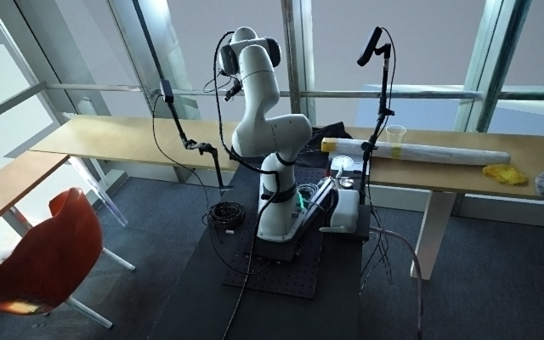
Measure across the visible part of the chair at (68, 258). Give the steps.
Physical size ≈ 60.8 cm
Endpoints: (62, 302), (79, 188)
Size in pixels = √((79 − 62)² + (302 − 188)²) = 115 px
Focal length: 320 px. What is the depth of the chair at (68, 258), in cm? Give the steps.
Depth = focal length × physical size ÷ size in pixels = 320 × 60.8 ÷ 115 = 169.2 cm
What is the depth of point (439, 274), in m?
1.856
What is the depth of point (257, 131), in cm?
97.3
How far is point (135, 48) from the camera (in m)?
2.074
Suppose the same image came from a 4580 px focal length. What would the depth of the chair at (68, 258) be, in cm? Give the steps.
Depth = focal length × physical size ÷ size in pixels = 4580 × 60.8 ÷ 115 = 2421.4 cm
